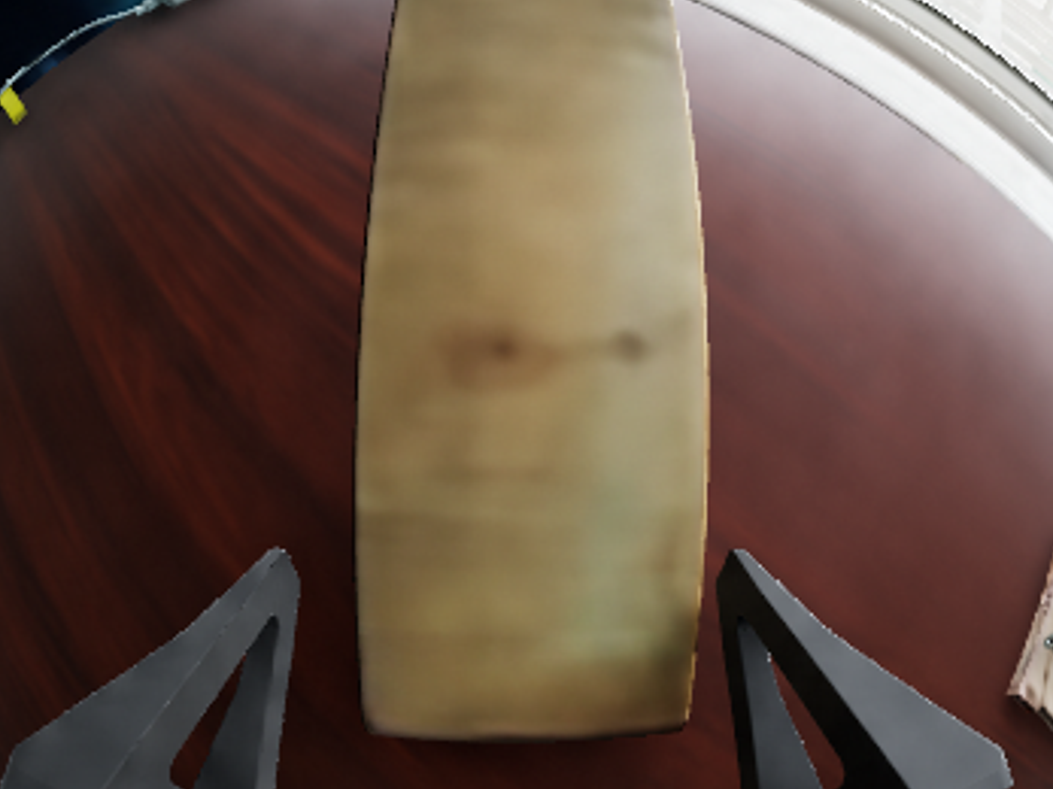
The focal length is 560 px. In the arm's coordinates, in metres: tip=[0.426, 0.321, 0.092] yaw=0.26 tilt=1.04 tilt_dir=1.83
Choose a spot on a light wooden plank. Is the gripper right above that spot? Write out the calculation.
Light wooden plank: pixel (562, 386)
Where the gripper would land: (507, 579)
Error right in the image ≈ 0.012 m
Error up in the image ≈ 0.038 m
Image right, in the arm's axes = (cos(yaw), sin(yaw)) = (cos(0.26), sin(0.26)) = (0.966, 0.257)
Image up, in the arm's axes = (-sin(yaw), cos(yaw)) = (-0.257, 0.966)
Move = error right * image right + error up * image up = 0.012 * (0.966, 0.257) + 0.038 * (-0.257, 0.966) = (0.002, 0.040) m
New position = tip + move = (0.426, 0.321) + (0.002, 0.040) = (0.428, 0.361) m
Length of the move = sqrt(0.002^2 + 0.040^2) = 0.040 m
Lined up (within 0.02 m)? 0.040 >= 0.02, so no
